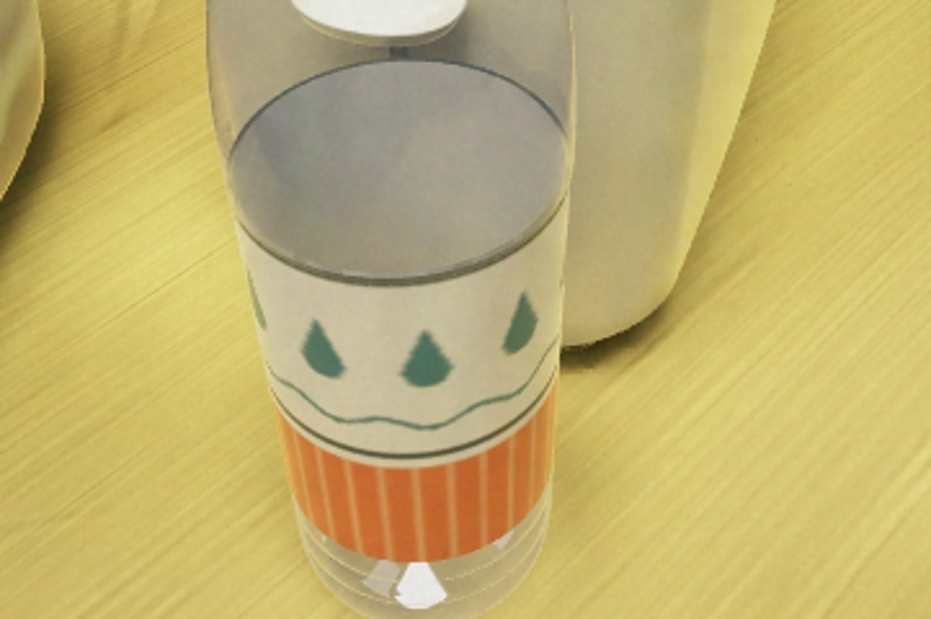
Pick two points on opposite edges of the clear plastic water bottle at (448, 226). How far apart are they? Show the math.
Actual size ≈ 5.8 cm
Endpoints: (235, 226), (566, 226)
Size in pixels = 566 − 235 = 331 px
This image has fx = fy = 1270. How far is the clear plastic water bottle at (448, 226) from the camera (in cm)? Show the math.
Distance = focal length × actual size ÷ size in pixels = 1270 × 5.8 ÷ 331 = 22.3 cm
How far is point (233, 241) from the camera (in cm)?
39.4
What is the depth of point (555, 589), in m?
0.312
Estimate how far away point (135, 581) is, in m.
0.314
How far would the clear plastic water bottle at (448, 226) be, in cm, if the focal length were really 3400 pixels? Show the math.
Distance = focal length × actual size ÷ size in pixels = 3400 × 5.8 ÷ 331 = 59.6 cm
